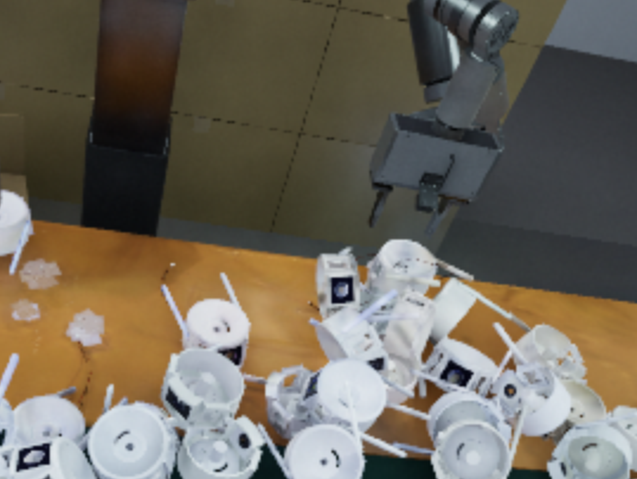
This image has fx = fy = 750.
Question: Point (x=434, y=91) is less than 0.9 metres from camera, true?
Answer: no

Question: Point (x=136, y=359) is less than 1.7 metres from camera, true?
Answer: yes

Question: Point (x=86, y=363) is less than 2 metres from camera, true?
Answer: yes

